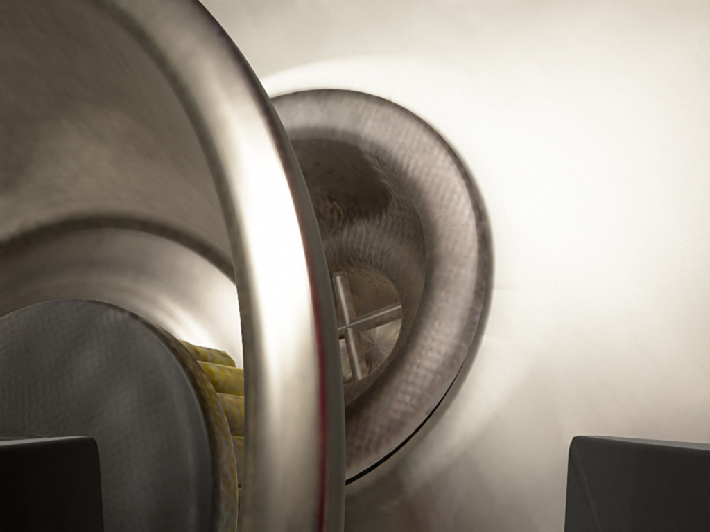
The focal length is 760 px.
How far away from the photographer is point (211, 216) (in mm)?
183

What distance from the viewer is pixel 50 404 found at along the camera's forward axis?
151 millimetres

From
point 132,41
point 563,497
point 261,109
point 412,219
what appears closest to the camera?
point 261,109

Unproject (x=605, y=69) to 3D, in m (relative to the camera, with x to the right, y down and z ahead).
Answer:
(0.060, -0.047, 0.183)

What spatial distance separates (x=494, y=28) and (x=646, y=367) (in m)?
0.097

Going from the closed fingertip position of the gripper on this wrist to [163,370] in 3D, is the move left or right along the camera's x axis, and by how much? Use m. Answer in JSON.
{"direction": "left", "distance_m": 0.034}

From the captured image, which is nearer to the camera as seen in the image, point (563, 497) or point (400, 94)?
point (563, 497)

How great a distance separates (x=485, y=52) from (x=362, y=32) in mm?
39

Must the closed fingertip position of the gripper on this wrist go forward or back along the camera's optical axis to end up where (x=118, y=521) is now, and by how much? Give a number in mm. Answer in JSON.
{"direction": "forward", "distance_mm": 63}

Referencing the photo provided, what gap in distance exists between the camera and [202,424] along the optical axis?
5.37 inches

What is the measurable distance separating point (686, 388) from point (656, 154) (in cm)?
5.3

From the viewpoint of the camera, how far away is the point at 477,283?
17.9cm

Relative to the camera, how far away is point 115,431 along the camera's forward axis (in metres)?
0.143

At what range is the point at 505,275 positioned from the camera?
0.176 metres

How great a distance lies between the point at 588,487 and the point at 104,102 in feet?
0.483

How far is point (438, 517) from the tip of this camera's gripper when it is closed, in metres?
0.097

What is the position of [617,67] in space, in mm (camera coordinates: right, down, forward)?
(63, -47, 182)

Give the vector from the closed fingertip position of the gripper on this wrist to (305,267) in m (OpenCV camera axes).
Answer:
(-0.004, -0.022, 0.025)

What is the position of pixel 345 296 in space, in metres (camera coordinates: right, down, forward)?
(-0.003, 0.010, 0.250)

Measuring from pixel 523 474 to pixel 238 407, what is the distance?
0.061 m

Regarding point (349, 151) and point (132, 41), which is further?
point (349, 151)

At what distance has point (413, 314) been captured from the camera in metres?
0.227

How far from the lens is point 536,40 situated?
7.64 inches

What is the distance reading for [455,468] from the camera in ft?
0.540

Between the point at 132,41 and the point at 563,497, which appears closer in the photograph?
the point at 132,41

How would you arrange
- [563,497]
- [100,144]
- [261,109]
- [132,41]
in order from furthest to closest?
[100,144]
[563,497]
[132,41]
[261,109]
